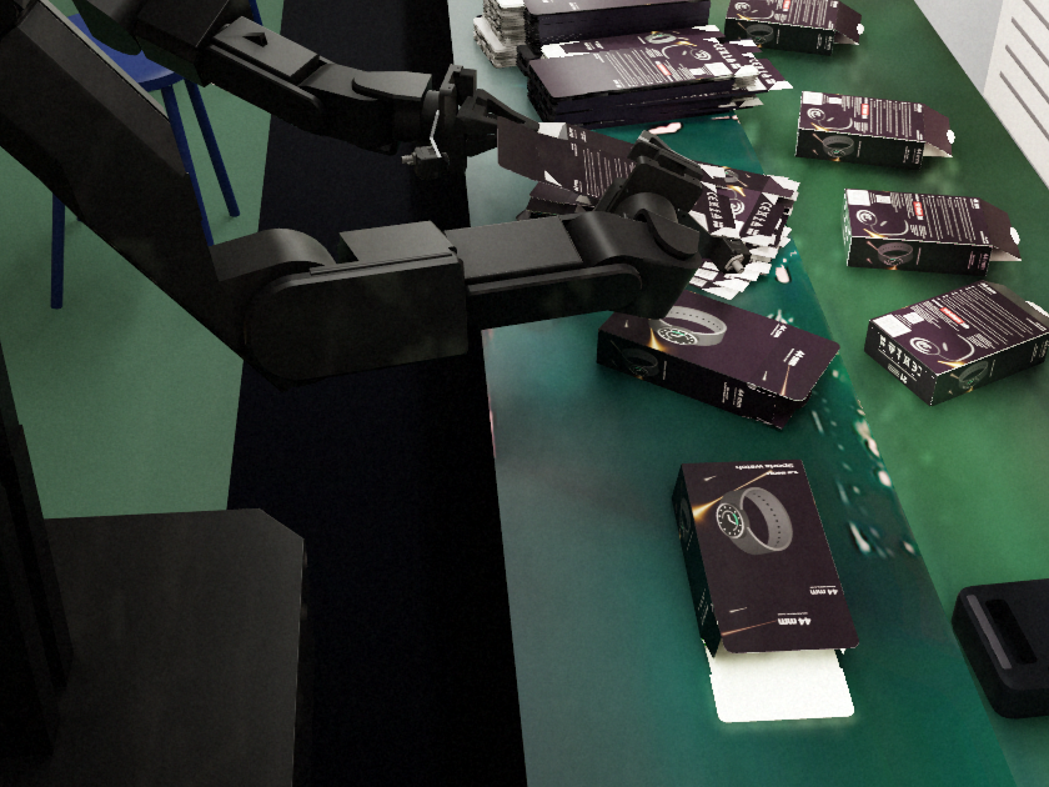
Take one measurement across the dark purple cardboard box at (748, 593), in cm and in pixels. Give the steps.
Actual size ≈ 11.2 cm
Opposite edges: (693, 605), (837, 574)
Size in the image = √((837 - 693)² + (605 - 574)²) = 147 px
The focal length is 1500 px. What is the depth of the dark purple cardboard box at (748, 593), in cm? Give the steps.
Distance from the camera = focal length · actual size / size in the image = 1500 · 11.2 / 147 = 114.3 cm
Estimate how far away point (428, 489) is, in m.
2.37
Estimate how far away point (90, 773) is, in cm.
162.3
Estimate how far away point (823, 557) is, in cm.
115.5
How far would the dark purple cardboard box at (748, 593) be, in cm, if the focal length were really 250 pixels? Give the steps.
Distance from the camera = focal length · actual size / size in the image = 250 · 11.2 / 147 = 19.0 cm
